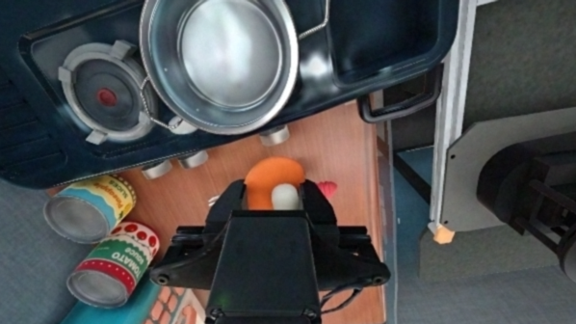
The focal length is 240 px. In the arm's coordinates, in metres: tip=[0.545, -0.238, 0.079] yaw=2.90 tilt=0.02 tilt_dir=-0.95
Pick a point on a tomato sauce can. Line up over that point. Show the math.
Tomato sauce can: pixel (134, 239)
Going straight down, the gripper lands at: (277, 136)
Offset right in the image: about -0.178 m
Offset up in the image: about -0.125 m
Image right, in the arm's axes = (cos(yaw), sin(yaw)) = (cos(2.90), sin(2.90)) = (-0.971, 0.239)
Image up, in the arm's axes = (-sin(yaw), cos(yaw)) = (-0.239, -0.971)
Move = offset right * image right + offset up * image up = -0.178 * (-0.971, 0.239) + (-0.125) * (-0.239, -0.971) = (0.203, 0.079) m
New position = tip + move = (0.545, -0.238) + (0.203, 0.079) = (0.748, -0.159) m
Length of the move = sqrt(0.203^2 + 0.079^2) = 0.218 m
Already lined up (within 0.02 m)? 0.218 >= 0.02, so no
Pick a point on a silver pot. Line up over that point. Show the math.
Silver pot: pixel (251, 53)
Going straight down, the gripper lands at: (277, 136)
Offset right in the image: about -0.017 m
Offset up in the image: about 0.083 m
Image right, in the arm's axes = (cos(yaw), sin(yaw)) = (cos(2.90), sin(2.90)) = (-0.971, 0.239)
Image up, in the arm's axes = (-sin(yaw), cos(yaw)) = (-0.239, -0.971)
Move = offset right * image right + offset up * image up = -0.017 * (-0.971, 0.239) + 0.083 * (-0.239, -0.971) = (-0.003, -0.085) m
New position = tip + move = (0.545, -0.238) + (-0.003, -0.085) = (0.542, -0.323) m
Length of the move = sqrt((-0.003)^2 + (-0.085)^2) = 0.085 m
Already lined up (within 0.02 m)? 0.085 >= 0.02, so no
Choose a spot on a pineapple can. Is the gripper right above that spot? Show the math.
Pineapple can: pixel (88, 211)
Going straight down, the gripper lands at: (277, 136)
Offset right in the image: about -0.197 m
Offset up in the image: about -0.065 m
Image right, in the arm's axes = (cos(yaw), sin(yaw)) = (cos(2.90), sin(2.90)) = (-0.971, 0.239)
Image up, in the arm's axes = (-sin(yaw), cos(yaw)) = (-0.239, -0.971)
Move = offset right * image right + offset up * image up = -0.197 * (-0.971, 0.239) + (-0.065) * (-0.239, -0.971) = (0.207, 0.016) m
New position = tip + move = (0.545, -0.238) + (0.207, 0.016) = (0.752, -0.222) m
Length of the move = sqrt(0.207^2 + 0.016^2) = 0.208 m
Lined up (within 0.02 m)? 0.208 >= 0.02, so no
